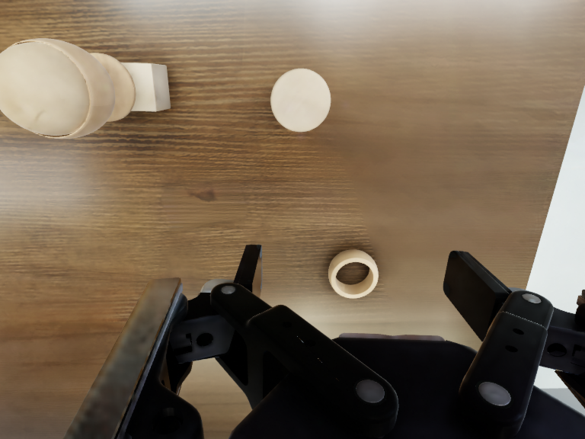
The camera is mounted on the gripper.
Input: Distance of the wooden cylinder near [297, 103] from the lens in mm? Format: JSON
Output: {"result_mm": 165}
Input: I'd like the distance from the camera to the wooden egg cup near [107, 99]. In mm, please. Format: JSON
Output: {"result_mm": 179}
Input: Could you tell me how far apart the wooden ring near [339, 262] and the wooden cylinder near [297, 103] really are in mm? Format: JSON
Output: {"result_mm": 154}
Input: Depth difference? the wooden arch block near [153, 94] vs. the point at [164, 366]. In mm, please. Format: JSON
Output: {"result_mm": 134}
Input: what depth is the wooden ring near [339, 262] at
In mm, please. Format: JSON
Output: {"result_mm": 284}
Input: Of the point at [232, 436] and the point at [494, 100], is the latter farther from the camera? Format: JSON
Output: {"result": true}
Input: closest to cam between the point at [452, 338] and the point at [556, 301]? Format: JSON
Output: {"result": "point at [452, 338]"}
